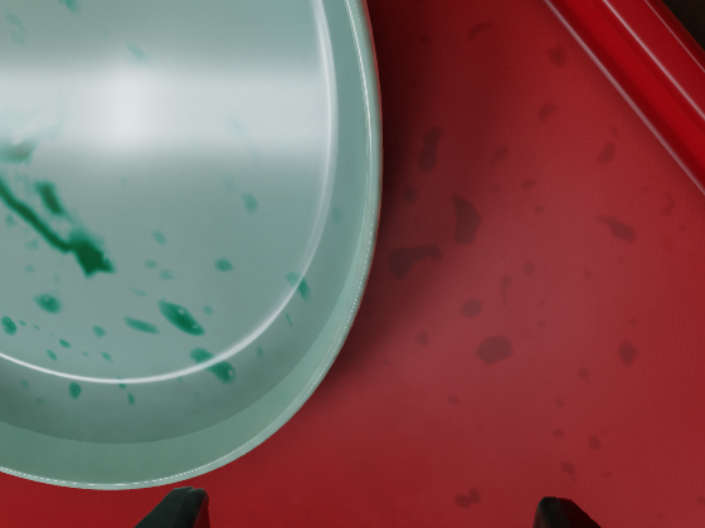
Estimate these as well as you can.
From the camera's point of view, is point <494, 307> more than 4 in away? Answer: Yes.
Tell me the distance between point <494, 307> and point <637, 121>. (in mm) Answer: 43 mm.
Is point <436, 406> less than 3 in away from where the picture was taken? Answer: No.
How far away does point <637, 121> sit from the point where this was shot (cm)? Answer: 15.2 cm.
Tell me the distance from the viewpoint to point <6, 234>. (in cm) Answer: 21.7 cm.
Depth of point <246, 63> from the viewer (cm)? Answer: 17.3 cm.
